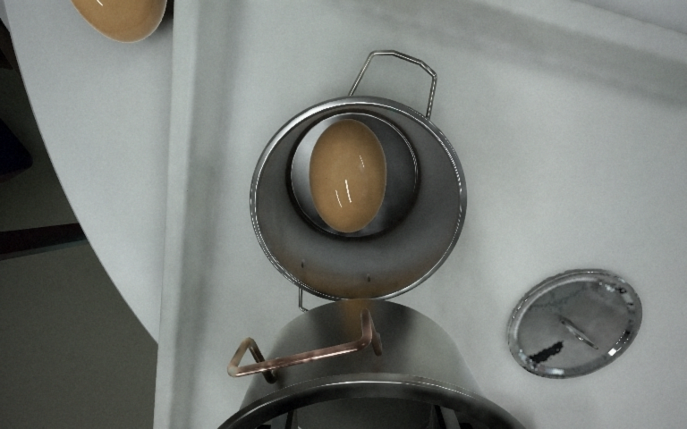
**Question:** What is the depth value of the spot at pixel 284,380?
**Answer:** 8.2cm

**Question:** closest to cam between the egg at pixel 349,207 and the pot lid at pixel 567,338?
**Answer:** the egg

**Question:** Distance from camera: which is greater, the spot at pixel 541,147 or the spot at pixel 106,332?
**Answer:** the spot at pixel 106,332

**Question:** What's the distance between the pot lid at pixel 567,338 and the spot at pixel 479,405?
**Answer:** 22.6cm

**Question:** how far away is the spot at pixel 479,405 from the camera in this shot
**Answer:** 7.0cm

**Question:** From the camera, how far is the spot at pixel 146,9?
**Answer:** 14.5cm

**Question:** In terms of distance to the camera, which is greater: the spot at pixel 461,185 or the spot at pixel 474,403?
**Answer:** the spot at pixel 461,185

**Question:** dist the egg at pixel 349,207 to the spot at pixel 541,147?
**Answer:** 13.4cm

